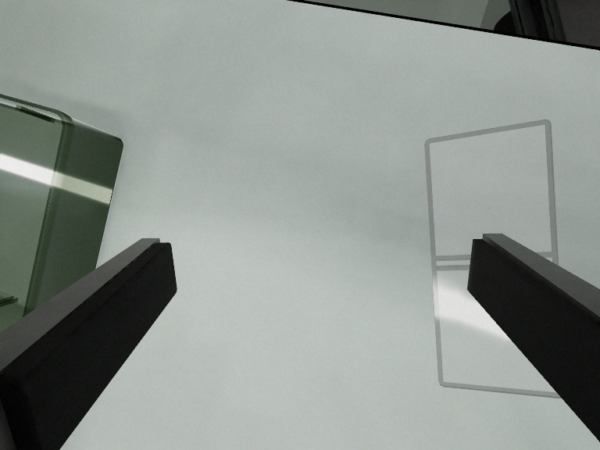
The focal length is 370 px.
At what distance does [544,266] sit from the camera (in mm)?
64

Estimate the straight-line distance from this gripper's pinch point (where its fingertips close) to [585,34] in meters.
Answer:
0.559

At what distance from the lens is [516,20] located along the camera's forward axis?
1.915 ft

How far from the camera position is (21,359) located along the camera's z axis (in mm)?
44

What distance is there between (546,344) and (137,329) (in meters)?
0.067

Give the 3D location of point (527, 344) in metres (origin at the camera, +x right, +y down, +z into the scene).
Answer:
(0.037, 0.019, 0.060)

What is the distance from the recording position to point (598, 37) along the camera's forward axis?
0.451 meters

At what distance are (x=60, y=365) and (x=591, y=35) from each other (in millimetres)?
611

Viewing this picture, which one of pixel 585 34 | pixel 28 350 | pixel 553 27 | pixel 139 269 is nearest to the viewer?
pixel 28 350

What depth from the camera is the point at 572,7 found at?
1.498 feet

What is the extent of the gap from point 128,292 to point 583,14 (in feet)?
1.980

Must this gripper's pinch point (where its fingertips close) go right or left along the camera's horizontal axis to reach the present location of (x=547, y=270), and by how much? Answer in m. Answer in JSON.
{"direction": "right", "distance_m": 0.037}

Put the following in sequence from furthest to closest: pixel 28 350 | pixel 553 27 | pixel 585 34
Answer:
pixel 553 27
pixel 585 34
pixel 28 350

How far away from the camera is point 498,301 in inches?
2.73

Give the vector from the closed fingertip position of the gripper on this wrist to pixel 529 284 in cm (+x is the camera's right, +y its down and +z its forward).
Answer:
(3.2, 0.0, -2.4)

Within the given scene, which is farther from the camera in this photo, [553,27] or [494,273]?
[553,27]

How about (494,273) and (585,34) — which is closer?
(494,273)

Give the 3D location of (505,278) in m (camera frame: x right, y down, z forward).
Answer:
(0.037, 0.010, 0.067)

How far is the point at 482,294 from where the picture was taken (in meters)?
0.076

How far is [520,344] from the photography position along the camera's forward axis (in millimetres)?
62

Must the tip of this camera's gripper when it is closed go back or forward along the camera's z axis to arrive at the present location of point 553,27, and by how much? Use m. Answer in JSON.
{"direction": "forward", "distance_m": 0.407}

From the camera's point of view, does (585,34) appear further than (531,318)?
Yes

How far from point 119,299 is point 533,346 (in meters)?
0.066

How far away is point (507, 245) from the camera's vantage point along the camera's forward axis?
0.243 ft

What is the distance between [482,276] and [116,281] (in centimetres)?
7.0

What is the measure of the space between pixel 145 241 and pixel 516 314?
0.244 ft

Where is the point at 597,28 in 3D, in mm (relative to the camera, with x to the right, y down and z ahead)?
(359, -237, 451)
